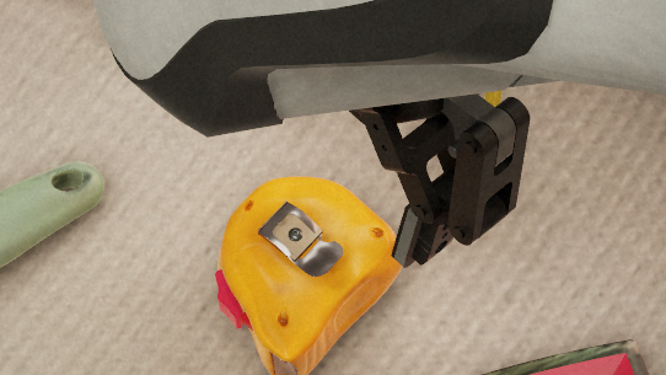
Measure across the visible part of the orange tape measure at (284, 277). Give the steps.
Real size ≈ 7.2 cm
Edge pixels: (237, 328), (358, 199)
Size in pixels = √((358 - 237)² + (328 - 199)²) = 177 px
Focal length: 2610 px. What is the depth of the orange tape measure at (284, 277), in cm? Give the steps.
Distance = focal length × real size / size in pixels = 2610 × 7.2 / 177 = 106.2 cm
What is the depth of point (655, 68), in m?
0.541
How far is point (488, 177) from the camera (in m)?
0.921
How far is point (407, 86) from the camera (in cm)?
72.8
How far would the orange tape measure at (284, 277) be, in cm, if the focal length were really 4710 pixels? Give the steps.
Distance = focal length × real size / size in pixels = 4710 × 7.2 / 177 = 191.6 cm
